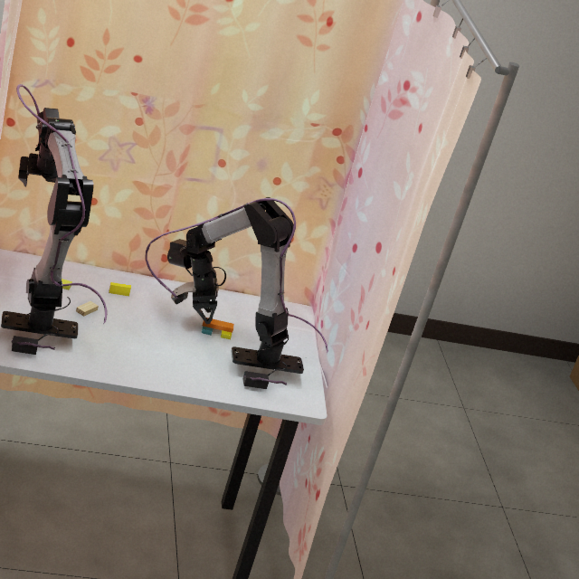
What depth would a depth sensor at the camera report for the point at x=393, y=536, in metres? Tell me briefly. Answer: Looks like 4.50 m.
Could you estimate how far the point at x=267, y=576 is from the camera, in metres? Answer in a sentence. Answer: It's roughly 4.17 m from the lens.
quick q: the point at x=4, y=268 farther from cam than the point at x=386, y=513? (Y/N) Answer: N.
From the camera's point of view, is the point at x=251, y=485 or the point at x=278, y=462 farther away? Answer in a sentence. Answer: It would be the point at x=251, y=485.
